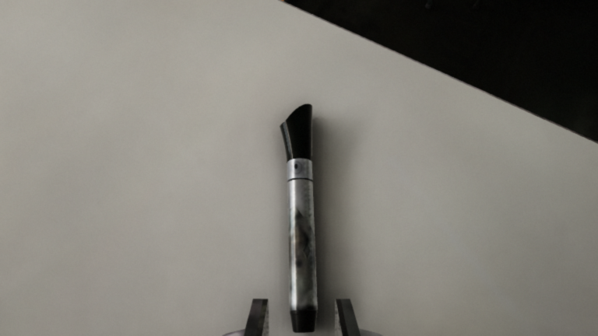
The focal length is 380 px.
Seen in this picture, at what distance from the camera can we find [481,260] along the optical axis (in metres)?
0.23

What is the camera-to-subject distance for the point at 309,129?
23.9 cm

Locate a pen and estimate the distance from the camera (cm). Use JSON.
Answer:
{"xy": [300, 278], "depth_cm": 20.5}

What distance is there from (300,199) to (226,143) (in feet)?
0.22

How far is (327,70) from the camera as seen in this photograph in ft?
0.90

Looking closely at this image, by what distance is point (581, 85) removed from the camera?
112.2cm

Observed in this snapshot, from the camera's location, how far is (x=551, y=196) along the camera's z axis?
23.9 cm

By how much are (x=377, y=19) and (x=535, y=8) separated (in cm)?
51.7

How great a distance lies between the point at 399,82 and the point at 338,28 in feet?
0.21

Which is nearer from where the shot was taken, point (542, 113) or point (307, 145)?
point (307, 145)

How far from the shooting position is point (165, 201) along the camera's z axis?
238mm

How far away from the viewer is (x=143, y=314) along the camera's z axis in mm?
214

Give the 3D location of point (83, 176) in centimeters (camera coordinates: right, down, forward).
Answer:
(-13.8, 0.6, 24.4)

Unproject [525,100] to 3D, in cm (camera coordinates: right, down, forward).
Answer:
(65.9, -19.5, 110.4)

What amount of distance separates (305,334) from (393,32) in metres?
1.15

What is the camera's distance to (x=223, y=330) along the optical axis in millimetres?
211

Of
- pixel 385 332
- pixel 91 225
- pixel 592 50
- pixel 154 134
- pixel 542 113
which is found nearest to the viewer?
pixel 385 332

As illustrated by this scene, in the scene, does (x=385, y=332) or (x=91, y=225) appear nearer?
(x=385, y=332)
